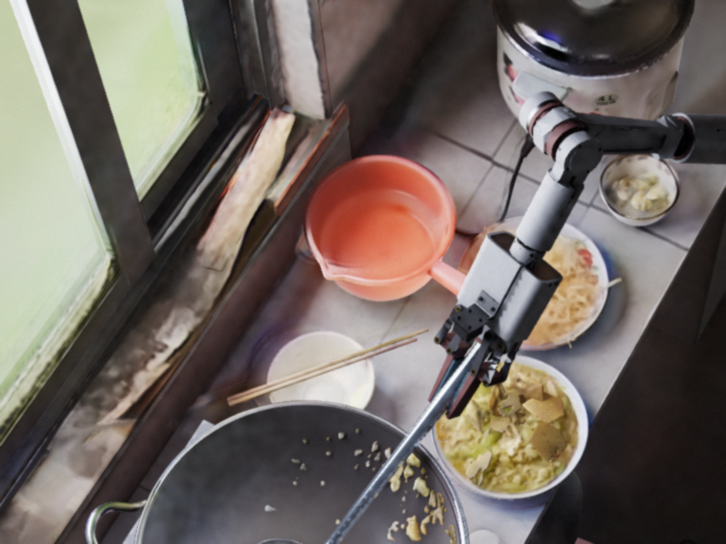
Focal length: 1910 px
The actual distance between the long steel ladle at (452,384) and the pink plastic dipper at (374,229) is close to 0.44 meters.
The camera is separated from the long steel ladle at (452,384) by 2.03 meters.
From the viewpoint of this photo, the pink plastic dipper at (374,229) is 2.43 meters away.
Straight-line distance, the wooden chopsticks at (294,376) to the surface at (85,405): 0.25 meters.
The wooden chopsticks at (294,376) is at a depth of 2.27 meters.
